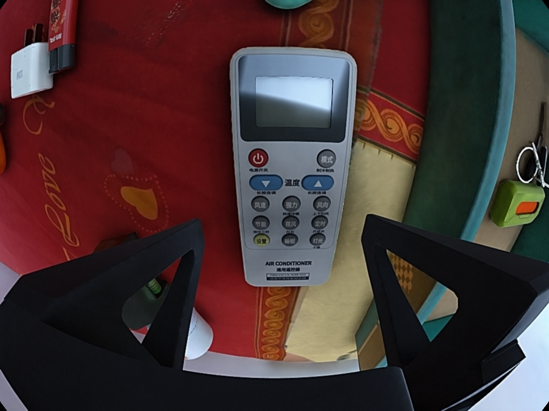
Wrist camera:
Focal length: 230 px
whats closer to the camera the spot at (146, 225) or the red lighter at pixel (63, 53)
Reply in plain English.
Between the spot at (146, 225) and the red lighter at pixel (63, 53), the lens is nearest to the red lighter at pixel (63, 53).
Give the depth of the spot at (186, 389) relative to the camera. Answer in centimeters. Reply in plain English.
The z-distance from the camera to the spot at (186, 389) is 1.8 cm.
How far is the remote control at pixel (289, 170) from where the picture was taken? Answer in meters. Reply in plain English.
In this image, the depth of the remote control at pixel (289, 170) is roughly 0.104 m.
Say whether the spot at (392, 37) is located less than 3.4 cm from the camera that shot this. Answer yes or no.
no
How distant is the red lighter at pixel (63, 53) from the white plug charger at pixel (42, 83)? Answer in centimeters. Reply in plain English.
The real-world distance between the white plug charger at pixel (42, 83) and the red lighter at pixel (63, 53) is approximately 2.5 cm.
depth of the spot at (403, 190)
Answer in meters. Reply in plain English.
The spot at (403, 190) appears at a camera distance of 0.127 m.
